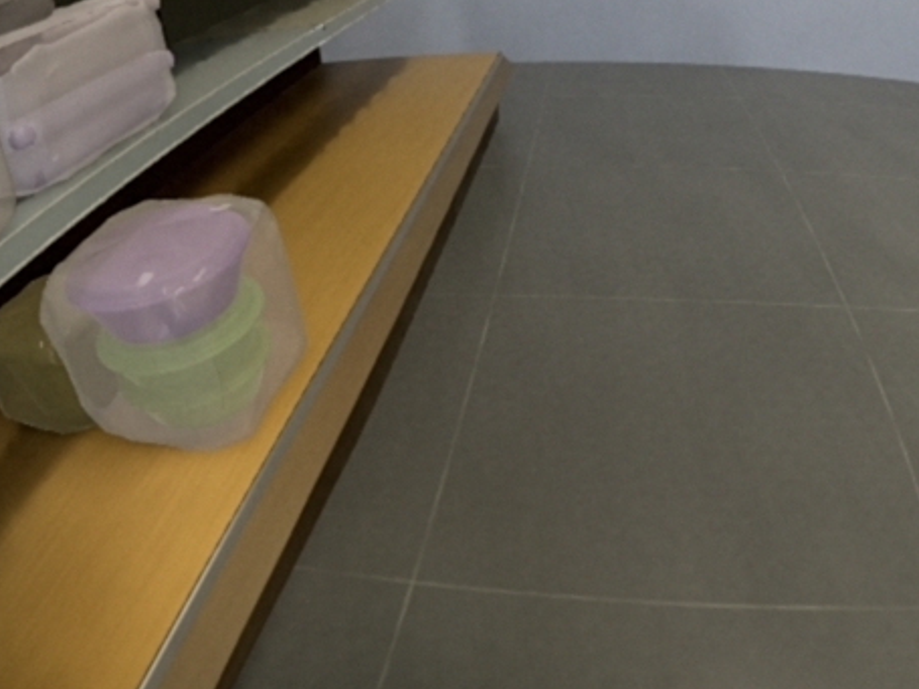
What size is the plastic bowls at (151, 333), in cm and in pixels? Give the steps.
Physical size ≈ 23.9 cm
Opposite edges: (61, 357), (296, 295)
Apparent size = √((296 - 61)² + (357 - 295)²) = 243 px
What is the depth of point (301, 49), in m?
0.997
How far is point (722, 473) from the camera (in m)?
0.831
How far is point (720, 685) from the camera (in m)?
0.613
